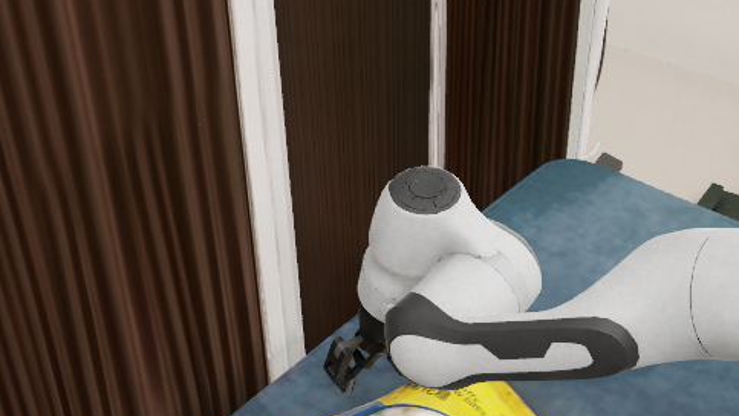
Tell me if the spot at pixel (37,268) is farther away than the spot at pixel (721,351).
A) No
B) Yes
Answer:
B
Okay, the spot at pixel (715,167) versus the spot at pixel (22,199): which one's closer to the camera?
A) the spot at pixel (715,167)
B) the spot at pixel (22,199)
Answer:
B
Is the spot at pixel (453,54) less than 8.9 ft from the camera?
A) Yes
B) No
Answer:
A
